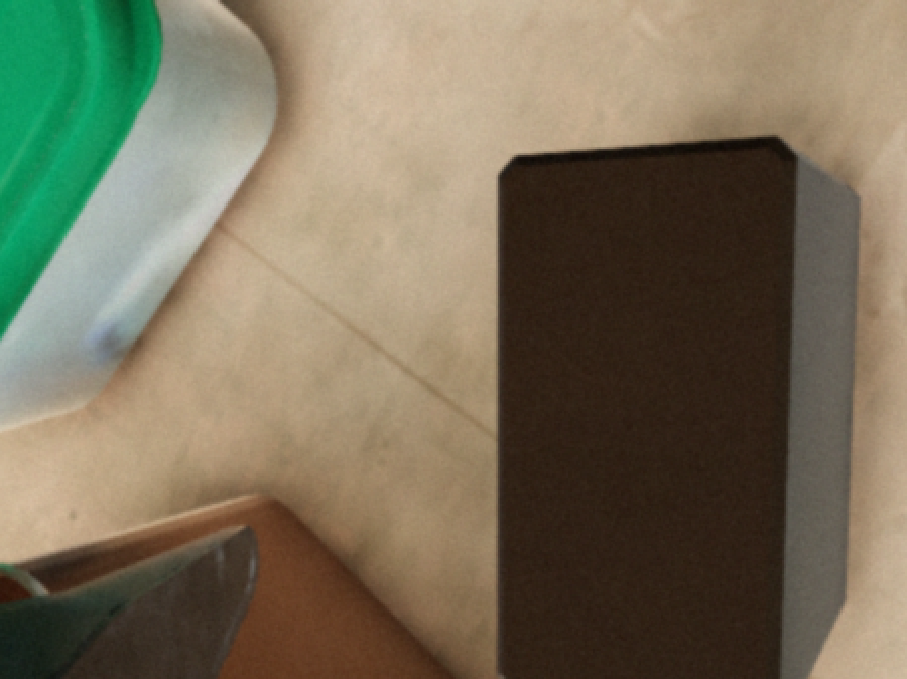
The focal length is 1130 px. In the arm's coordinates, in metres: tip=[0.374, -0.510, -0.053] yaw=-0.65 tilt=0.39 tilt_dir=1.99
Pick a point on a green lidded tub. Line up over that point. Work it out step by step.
Green lidded tub: pixel (138, 226)
Spot straight below the gripper: (736, 472)
Error right in the image ~ -0.150 m
Error up in the image ~ 0.040 m
Image right, in the arm's axes = (cos(yaw), sin(yaw)) = (cos(-0.65), sin(-0.65)) = (0.796, -0.605)
Image up, in the arm's axes = (-sin(yaw), cos(yaw)) = (0.605, 0.796)
Move = error right * image right + error up * image up = -0.150 * (0.796, -0.605) + 0.040 * (0.605, 0.796) = (-0.095, 0.123) m
Goal = tip + move = (0.374, -0.510) + (-0.095, 0.123) = (0.279, -0.387) m
Distance to move = sqrt((-0.095)**2 + 0.123**2) = 0.155 m
Lined up before moving (within 0.02 m)? 0.155 >= 0.02, so no
